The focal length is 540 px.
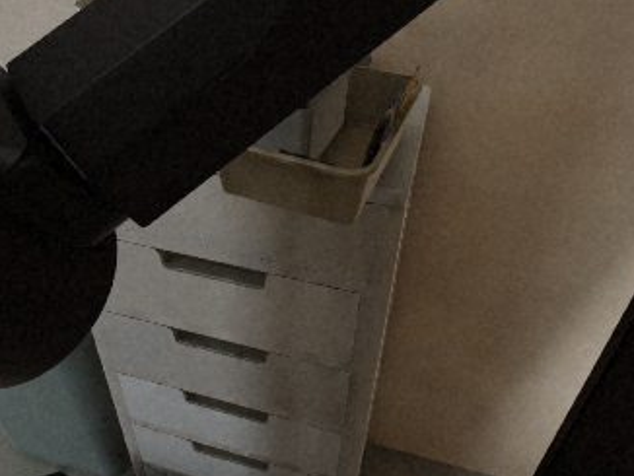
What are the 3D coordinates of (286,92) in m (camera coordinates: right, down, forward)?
(-0.014, -0.068, 0.247)

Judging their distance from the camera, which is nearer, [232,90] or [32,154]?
[32,154]

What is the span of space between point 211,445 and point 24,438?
57.5cm

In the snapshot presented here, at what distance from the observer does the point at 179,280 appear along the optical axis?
0.789 m

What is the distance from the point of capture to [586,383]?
44.74 inches

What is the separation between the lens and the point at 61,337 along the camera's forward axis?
0.851 ft

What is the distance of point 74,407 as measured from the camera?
1146 mm

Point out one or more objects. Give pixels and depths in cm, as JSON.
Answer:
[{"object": "white cabinet drawer", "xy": [304, 453], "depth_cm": 99.6}]

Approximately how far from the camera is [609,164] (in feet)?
2.730

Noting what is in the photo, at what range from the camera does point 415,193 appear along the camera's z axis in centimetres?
95.4

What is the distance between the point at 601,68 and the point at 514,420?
0.834 metres

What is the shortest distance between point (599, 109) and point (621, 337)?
0.476 m

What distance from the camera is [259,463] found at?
1086mm

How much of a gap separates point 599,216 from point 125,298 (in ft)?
2.543

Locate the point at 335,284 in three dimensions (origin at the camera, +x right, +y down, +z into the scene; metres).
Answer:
(0.024, 0.059, 0.712)

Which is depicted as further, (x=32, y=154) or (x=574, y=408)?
(x=574, y=408)

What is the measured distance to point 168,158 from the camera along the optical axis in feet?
0.764

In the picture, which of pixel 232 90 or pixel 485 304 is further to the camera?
pixel 485 304
